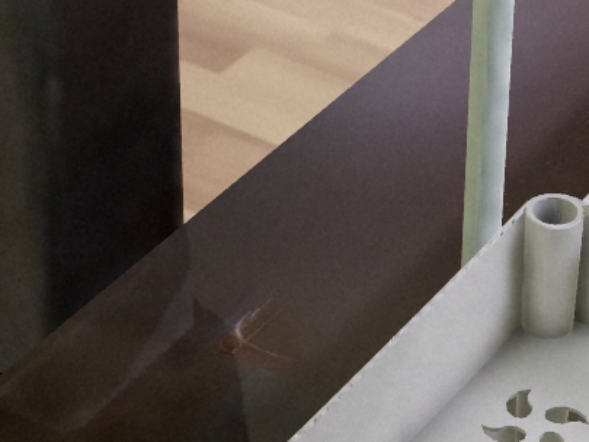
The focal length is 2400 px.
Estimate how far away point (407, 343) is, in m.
0.663
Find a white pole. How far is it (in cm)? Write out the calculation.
Pixel: (486, 108)
Edges: (469, 86), (508, 88)
Size in the image = sqrt((508 - 469)^2 + (88 - 86)^2) = 39 px
Real size ≈ 1.2 cm
Depth = focal length * real size / size in the image = 2400 * 1.2 / 39 = 73.8 cm
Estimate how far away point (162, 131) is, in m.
1.023
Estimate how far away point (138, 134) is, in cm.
100.7
